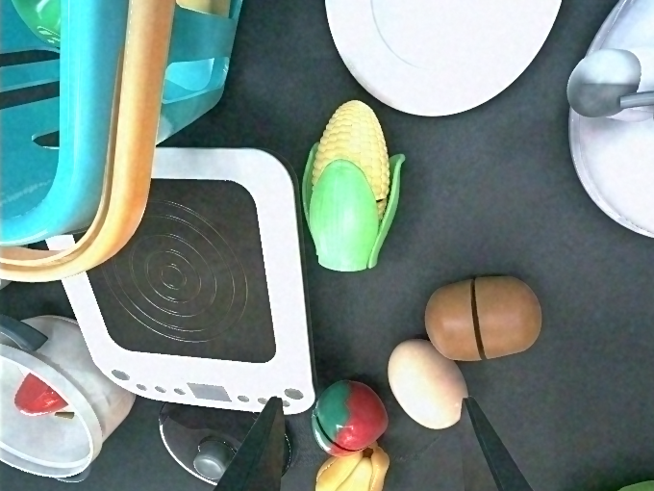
**what is distance between the toy corn cob at (x=346, y=223) and the brown toy vegetable at (x=450, y=304)
Use mm. Use a full sentence.**
As the crow flies, the toy corn cob at (x=346, y=223) to the brown toy vegetable at (x=450, y=304) is 69 mm.

**Looking at the toy corn cob at (x=346, y=223), how wide is it in mm? Use a full sentence.**
To grasp the toy corn cob at (x=346, y=223), the gripper must open about 33 mm.

**Of the toy corn cob at (x=346, y=223) and the toy egg, which one is farther from the camera? Use a full sentence.**
Seen from the camera, of the toy egg and the toy corn cob at (x=346, y=223) the further one is the toy egg.

